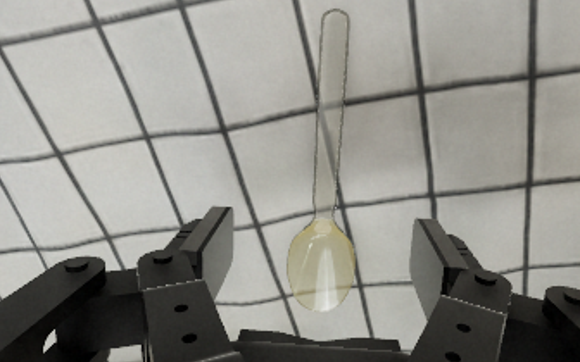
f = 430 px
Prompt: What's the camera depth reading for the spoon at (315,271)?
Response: Around 20.1 cm.

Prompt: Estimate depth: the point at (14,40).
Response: Around 15.9 cm.

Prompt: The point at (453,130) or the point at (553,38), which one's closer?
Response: The point at (553,38).

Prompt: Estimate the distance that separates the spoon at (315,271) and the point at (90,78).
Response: Around 12.5 cm.

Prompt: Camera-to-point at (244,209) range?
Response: Around 18.6 cm.

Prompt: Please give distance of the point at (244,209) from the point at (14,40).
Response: Around 10.7 cm.

